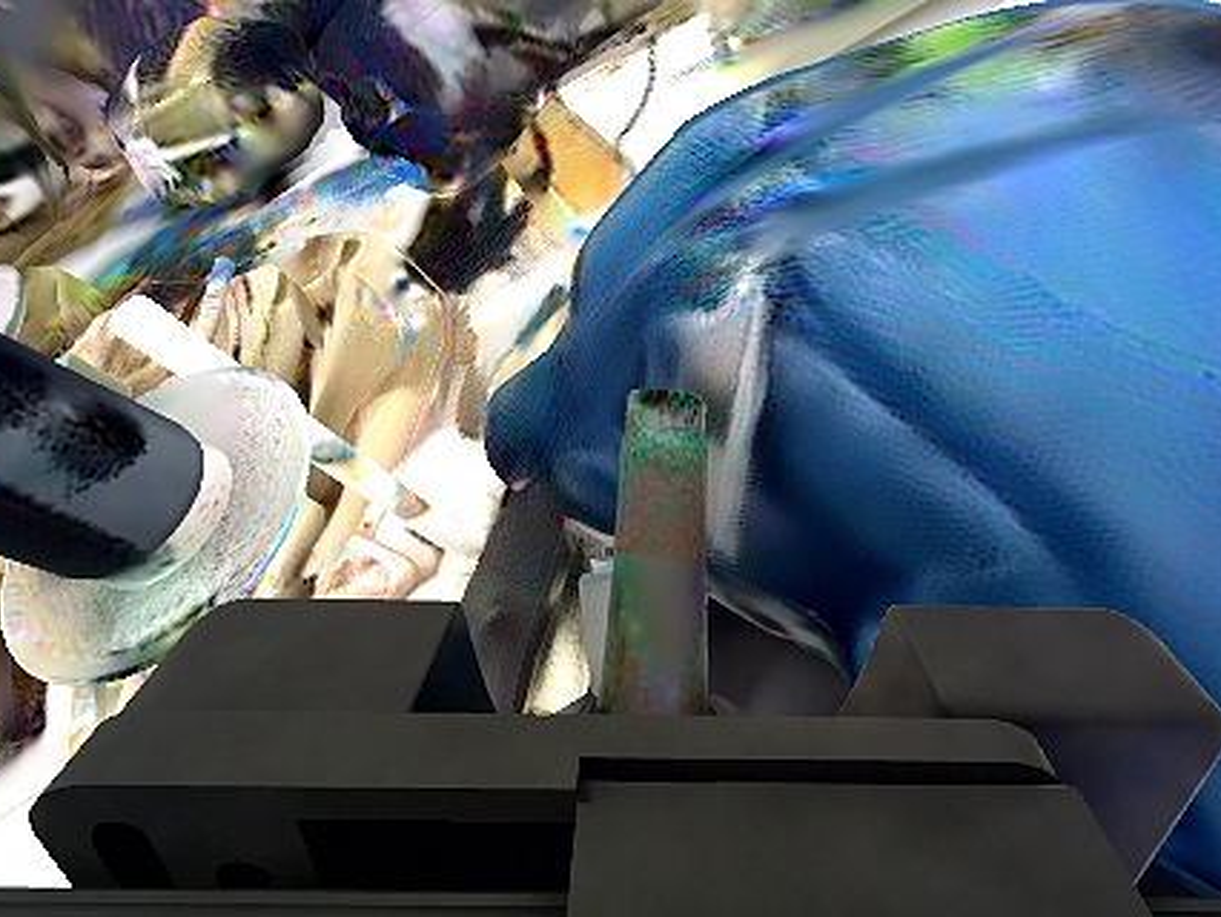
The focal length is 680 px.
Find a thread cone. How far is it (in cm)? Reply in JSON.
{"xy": [649, 534], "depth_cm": 14.3}
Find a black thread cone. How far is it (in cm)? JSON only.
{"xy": [1, 462], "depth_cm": 16.5}
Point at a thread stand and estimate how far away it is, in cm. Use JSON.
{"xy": [250, 437], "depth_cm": 22.8}
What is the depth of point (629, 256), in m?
0.392
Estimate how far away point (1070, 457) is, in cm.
19.5
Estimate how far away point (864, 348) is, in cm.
22.4
